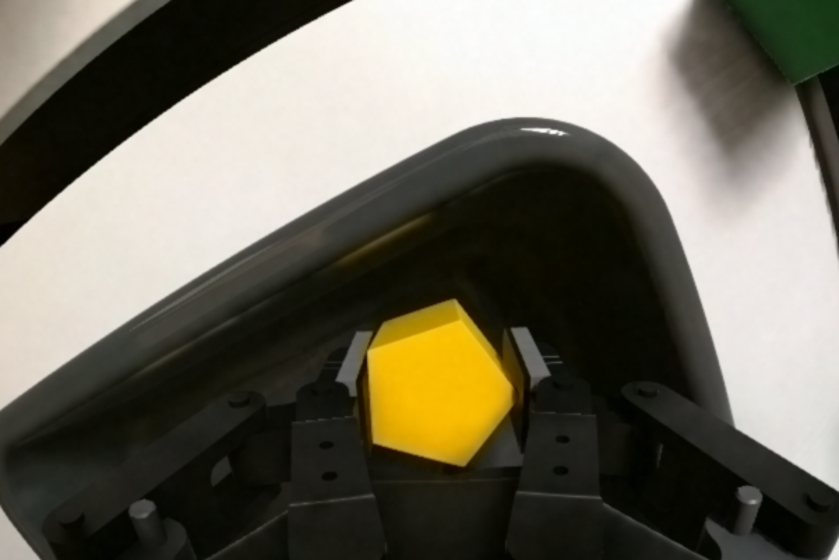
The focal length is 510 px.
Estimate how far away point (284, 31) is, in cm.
60.9
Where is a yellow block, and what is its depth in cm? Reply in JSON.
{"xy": [436, 379], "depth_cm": 12.4}
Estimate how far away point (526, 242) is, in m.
0.171
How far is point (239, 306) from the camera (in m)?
0.114
